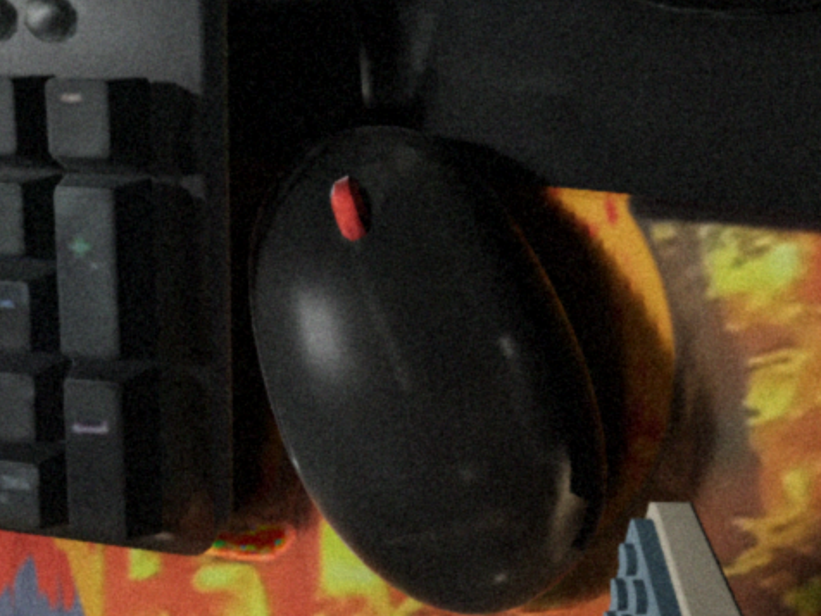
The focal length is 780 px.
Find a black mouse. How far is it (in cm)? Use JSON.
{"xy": [487, 432], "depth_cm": 14.2}
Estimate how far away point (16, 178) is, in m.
0.151
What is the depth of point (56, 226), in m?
0.148
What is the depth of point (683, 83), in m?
0.171
